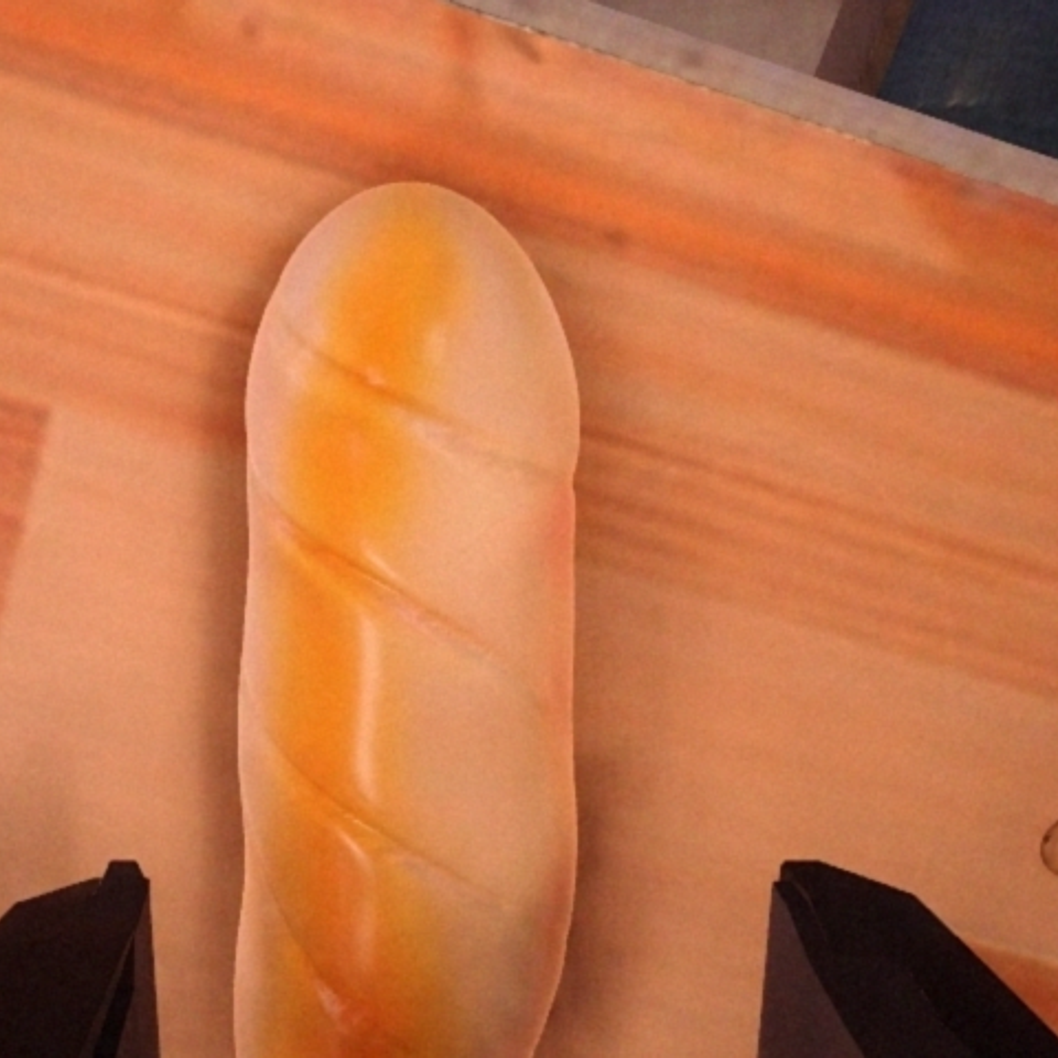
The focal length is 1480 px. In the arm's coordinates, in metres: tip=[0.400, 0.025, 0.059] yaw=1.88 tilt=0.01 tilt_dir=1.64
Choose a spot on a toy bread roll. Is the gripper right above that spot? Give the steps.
Toy bread roll: pixel (433, 851)
Going straight down, the gripper lands at: (454, 931)
Gap right in the picture ≈ -0.002 m
Gap up in the picture ≈ 0.008 m
Picture right, in the arm's axes = (cos(yaw), sin(yaw)) = (cos(1.88), sin(1.88)) = (-0.304, 0.953)
Picture up, in the arm's axes = (-sin(yaw), cos(yaw)) = (-0.953, -0.304)
Move = gap right · picture right + gap up · picture up = -0.002 · (-0.304, 0.953) + 0.008 · (-0.953, -0.304) = (-0.007, -0.004) m
Goal = tip + move = (0.400, 0.025) + (-0.007, -0.004) = (0.393, 0.021) m
Length of the move = √((-0.007)² + (-0.004)²) = 0.008 m
Lined up (within 0.02 m)? 0.008 < 0.02, so yes
